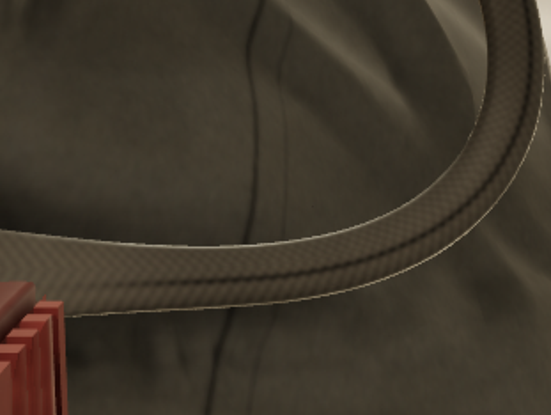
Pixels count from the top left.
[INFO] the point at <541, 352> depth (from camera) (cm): 30.9
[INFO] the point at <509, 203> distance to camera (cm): 33.9
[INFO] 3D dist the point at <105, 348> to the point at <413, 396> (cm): 6.5
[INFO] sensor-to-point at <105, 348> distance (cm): 25.3
